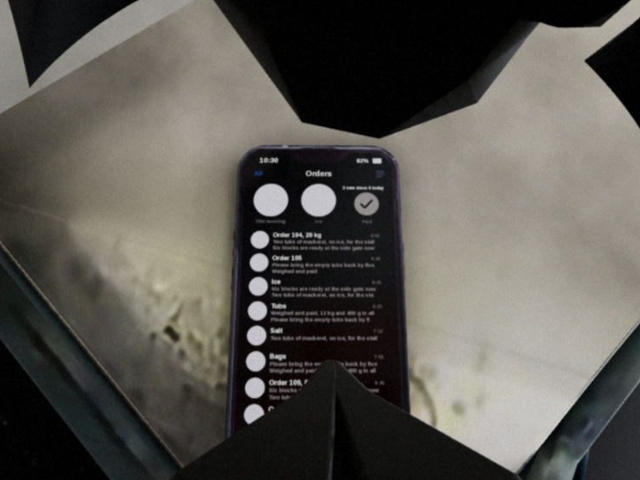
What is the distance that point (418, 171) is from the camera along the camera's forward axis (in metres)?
0.216

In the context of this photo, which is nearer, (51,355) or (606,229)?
(51,355)

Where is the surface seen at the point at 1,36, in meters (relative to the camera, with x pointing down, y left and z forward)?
(-0.055, 0.086, 0.122)

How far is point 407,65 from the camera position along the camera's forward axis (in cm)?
1.8

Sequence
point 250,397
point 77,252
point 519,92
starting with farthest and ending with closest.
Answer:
point 519,92
point 77,252
point 250,397

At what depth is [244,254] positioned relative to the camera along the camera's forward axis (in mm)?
194

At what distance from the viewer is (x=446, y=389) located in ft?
0.630

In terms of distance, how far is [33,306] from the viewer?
19.2 centimetres

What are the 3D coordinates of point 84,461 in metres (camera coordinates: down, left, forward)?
(0.285, 0.302, 0.582)

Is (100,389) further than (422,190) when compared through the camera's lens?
No

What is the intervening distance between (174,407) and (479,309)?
0.137 metres

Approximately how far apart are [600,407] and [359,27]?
230 millimetres

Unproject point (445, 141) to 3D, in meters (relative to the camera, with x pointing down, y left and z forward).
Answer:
(-0.048, -0.061, 0.221)

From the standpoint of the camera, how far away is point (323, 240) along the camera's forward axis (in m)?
0.196

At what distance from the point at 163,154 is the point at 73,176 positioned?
0.141ft

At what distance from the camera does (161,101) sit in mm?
224

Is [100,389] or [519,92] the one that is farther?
[519,92]

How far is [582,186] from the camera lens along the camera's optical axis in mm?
216

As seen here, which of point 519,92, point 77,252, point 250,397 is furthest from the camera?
point 519,92

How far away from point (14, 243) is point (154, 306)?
72 mm

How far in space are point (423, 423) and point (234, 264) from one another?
0.133 metres

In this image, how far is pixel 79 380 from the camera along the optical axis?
0.596 ft

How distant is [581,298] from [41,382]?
231mm
